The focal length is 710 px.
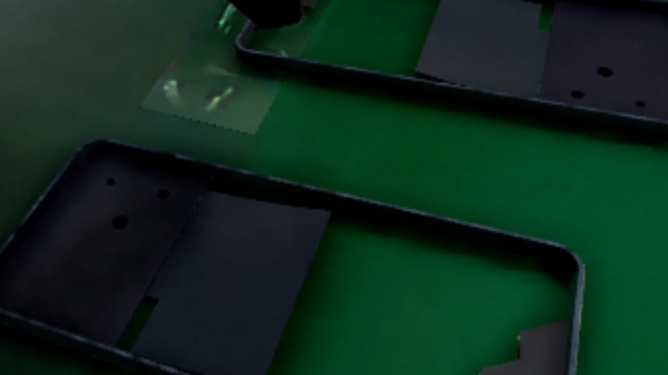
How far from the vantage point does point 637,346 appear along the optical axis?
205mm

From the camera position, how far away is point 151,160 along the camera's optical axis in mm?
245

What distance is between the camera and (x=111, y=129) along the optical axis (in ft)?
0.856

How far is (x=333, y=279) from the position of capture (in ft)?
0.711

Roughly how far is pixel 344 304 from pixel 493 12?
0.157 m

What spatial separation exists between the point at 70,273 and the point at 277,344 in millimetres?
71

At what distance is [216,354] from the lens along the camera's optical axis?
19.4cm

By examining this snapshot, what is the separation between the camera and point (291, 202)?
23.8cm

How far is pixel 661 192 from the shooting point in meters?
0.244

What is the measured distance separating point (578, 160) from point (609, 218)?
0.083 feet

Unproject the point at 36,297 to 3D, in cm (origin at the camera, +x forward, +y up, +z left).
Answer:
(20.6, -3.4, 9.1)

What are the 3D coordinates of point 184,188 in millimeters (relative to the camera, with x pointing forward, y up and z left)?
(237, 0, 51)

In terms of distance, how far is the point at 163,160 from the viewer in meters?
0.243

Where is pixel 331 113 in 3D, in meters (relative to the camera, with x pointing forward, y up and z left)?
(0.268, 0.028, 0.002)

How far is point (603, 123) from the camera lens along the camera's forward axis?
26.0 centimetres

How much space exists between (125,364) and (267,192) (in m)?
0.076

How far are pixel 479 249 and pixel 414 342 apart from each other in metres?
0.040

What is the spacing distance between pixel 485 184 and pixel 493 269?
0.114 ft
